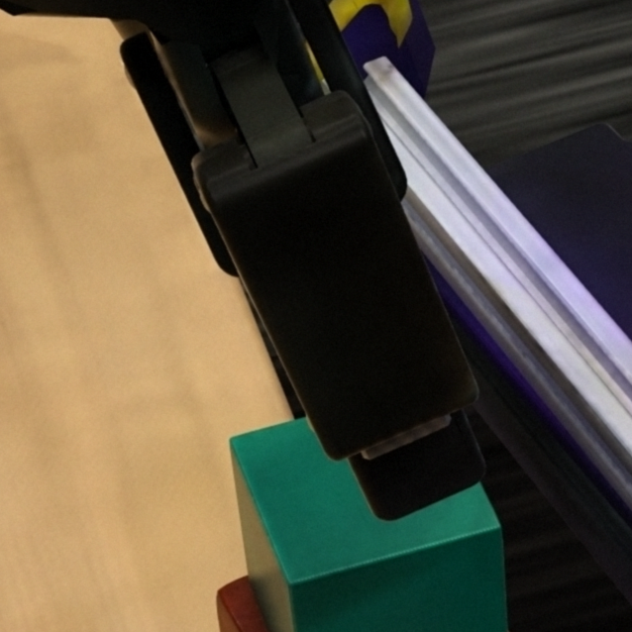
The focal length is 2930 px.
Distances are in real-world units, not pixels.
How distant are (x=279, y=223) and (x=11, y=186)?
56.9cm

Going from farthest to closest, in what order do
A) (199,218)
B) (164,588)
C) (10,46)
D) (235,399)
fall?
(10,46) → (235,399) → (164,588) → (199,218)

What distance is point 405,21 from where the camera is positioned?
1001 mm

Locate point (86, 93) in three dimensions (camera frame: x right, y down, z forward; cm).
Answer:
(-8.1, -7.9, 103.8)

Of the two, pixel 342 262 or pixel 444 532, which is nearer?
pixel 342 262

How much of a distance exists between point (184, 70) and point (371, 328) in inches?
1.98

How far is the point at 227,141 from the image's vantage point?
45.6 centimetres

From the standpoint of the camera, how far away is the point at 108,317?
94.9 centimetres

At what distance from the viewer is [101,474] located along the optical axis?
2.938ft

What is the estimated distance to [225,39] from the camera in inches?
18.17

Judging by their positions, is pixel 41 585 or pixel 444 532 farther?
pixel 41 585

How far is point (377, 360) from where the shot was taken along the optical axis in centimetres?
46.1

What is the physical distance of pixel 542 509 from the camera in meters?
2.256

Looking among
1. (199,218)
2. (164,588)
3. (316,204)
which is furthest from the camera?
(164,588)

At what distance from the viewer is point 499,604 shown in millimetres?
587

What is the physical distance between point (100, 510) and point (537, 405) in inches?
5.45

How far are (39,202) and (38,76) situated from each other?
7.1 cm

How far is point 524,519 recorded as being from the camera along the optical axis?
2.250 m

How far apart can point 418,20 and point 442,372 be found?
558 millimetres

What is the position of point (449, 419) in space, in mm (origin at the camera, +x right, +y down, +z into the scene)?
(22, 17, 494)

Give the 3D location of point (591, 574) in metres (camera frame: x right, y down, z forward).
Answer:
(0.207, 0.194, 2.202)

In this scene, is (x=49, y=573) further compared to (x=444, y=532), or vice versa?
(x=49, y=573)

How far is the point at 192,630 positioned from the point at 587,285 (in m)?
0.185
